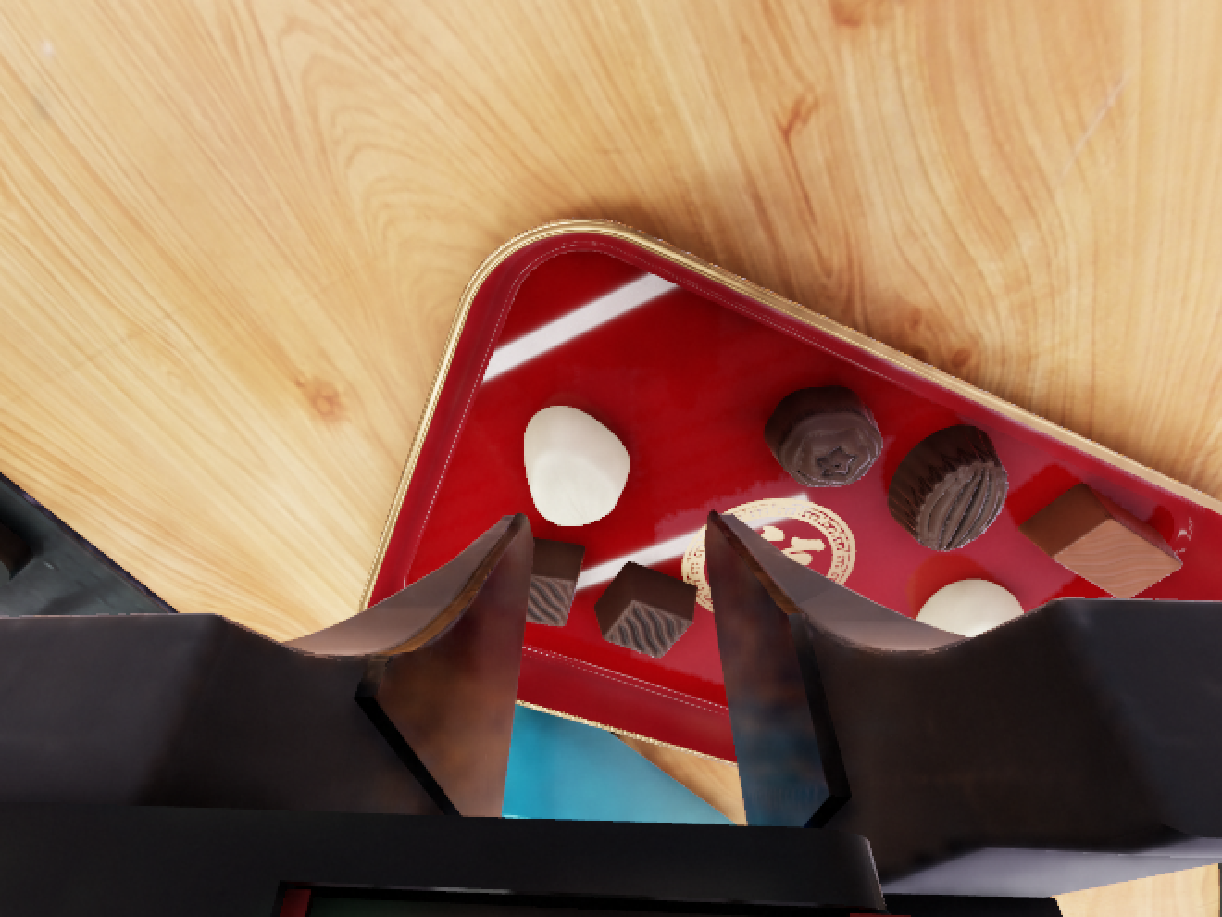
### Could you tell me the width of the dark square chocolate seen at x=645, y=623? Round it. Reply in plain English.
My estimate is 0.03m.

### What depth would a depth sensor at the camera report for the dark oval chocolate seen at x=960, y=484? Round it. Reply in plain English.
The dark oval chocolate seen at x=960, y=484 sits about 0.16m away.

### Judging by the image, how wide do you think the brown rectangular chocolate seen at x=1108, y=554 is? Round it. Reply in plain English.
Around 0.02m, I'd say.

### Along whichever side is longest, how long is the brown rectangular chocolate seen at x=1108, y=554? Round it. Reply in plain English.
That's around 0.04m.

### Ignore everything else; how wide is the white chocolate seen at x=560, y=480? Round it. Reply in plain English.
0.03m

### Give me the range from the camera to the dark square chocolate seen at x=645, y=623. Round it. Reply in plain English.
Maybe 0.20m.

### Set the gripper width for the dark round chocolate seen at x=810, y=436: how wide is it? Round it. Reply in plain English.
0.03m wide.

